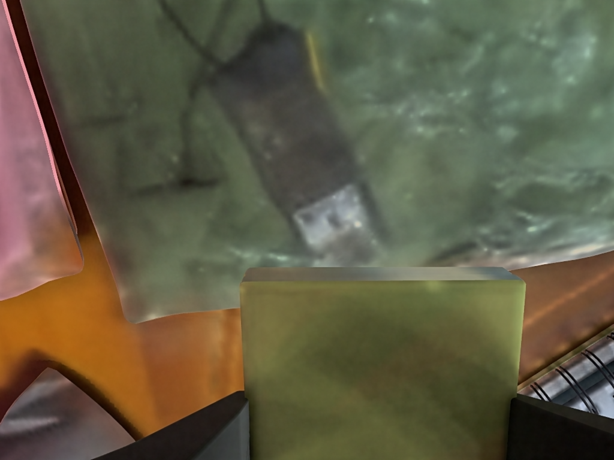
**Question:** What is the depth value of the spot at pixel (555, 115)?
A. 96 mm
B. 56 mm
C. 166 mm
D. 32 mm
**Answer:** C

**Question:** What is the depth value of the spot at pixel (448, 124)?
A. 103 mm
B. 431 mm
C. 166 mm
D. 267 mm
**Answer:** C

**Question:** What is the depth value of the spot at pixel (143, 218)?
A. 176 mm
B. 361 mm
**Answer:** A

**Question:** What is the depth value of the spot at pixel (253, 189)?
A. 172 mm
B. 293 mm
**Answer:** A

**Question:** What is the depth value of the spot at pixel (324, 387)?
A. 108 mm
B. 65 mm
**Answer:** B

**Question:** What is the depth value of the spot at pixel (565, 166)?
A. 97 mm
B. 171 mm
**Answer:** B

